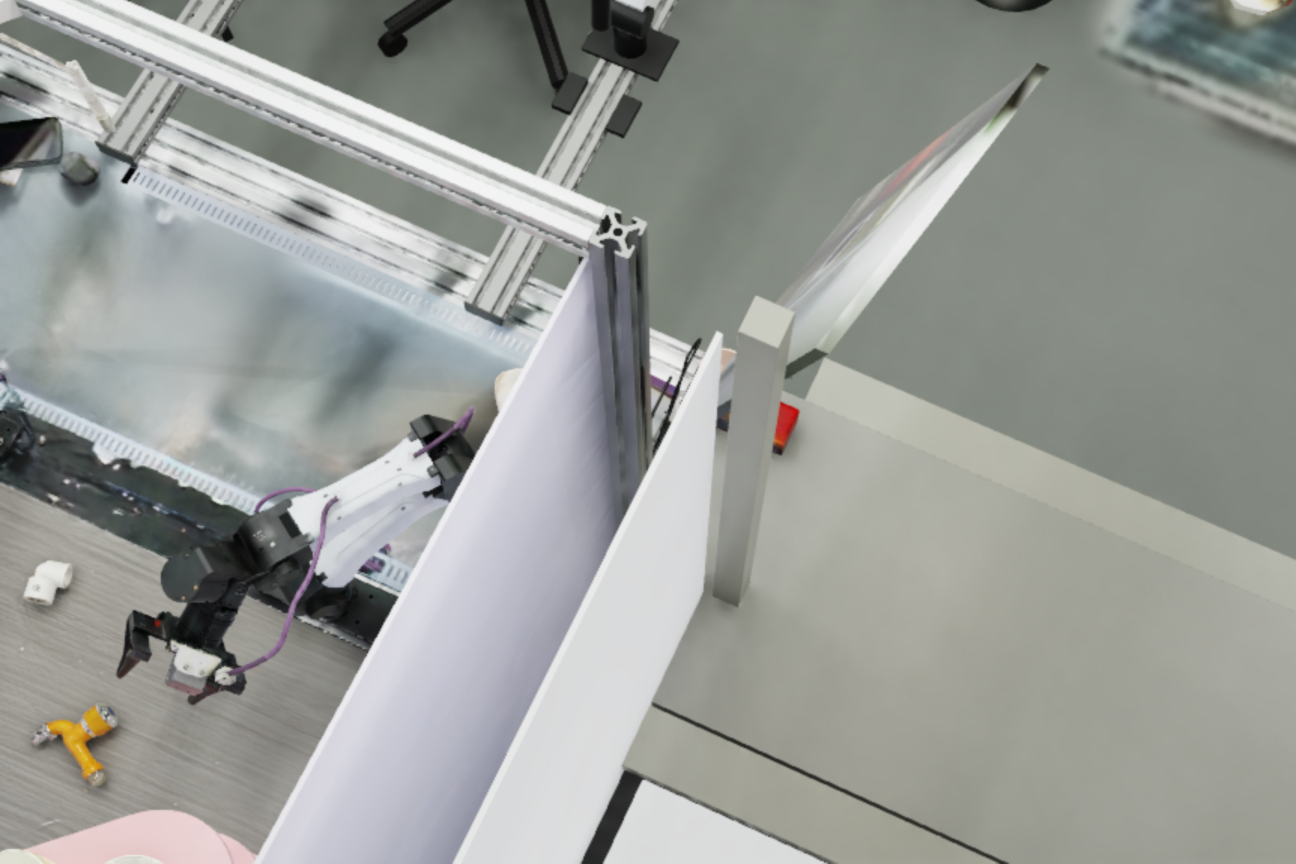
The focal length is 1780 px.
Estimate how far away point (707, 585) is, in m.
2.500
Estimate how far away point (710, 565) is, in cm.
251.0
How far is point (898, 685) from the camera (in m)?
2.466
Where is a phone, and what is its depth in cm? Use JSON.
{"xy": [24, 141], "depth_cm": 265.5}
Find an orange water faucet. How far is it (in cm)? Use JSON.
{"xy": [93, 770], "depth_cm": 234.6}
